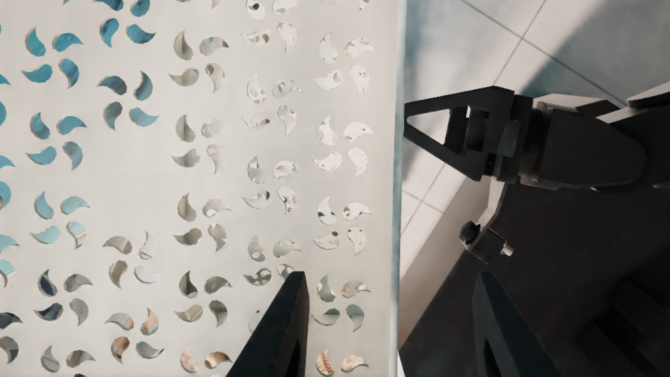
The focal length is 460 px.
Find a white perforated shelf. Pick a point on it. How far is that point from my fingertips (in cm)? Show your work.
Where the fingertips would meet: pixel (391, 284), depth ≈ 11.5 cm
White perforated shelf: pixel (151, 185), depth ≈ 16.0 cm
Forward = object depth - fingertip depth = 16.0 - 11.5 = 4.5 cm
Right of the fingertips ≈ -8.2 cm
Down from the fingertips ≈ -2.2 cm
Straight-line distance = sqrt(forward^2 + right^2 + down^2) = sqrt(4.5^2 + (-8.2)^2 + (-2.2)^2) = 9.6 cm
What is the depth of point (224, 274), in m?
0.163
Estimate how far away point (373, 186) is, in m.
0.158
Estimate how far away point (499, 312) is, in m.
0.096
